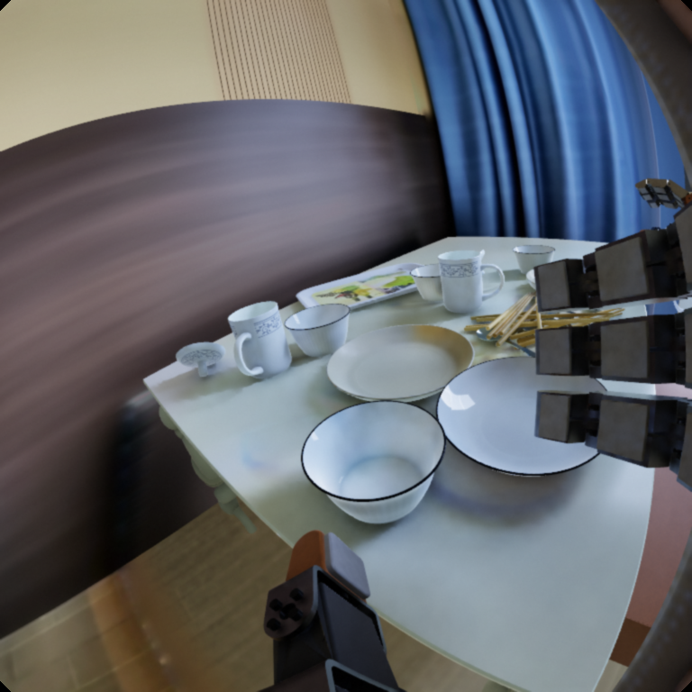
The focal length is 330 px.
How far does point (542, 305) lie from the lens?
0.568 ft

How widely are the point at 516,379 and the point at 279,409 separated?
29.4cm

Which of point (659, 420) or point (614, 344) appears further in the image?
point (614, 344)

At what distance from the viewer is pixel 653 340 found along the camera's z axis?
0.104 metres

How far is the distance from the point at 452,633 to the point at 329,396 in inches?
12.43

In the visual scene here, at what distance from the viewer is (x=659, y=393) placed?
1.562 feet

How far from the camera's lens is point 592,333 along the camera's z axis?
152 mm

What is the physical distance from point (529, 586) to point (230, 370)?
53.1 centimetres

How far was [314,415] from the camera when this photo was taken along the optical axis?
39.3cm

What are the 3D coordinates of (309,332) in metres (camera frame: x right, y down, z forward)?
(-0.055, -0.021, 0.502)

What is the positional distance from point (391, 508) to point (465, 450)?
0.089 metres

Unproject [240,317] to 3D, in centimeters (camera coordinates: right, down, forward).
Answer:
(-17.3, -4.6, 52.2)

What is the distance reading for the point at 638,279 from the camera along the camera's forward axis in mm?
107

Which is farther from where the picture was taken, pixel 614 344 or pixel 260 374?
pixel 260 374

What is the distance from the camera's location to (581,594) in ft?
0.440

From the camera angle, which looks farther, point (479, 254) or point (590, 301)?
point (479, 254)

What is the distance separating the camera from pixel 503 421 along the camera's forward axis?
30.5cm
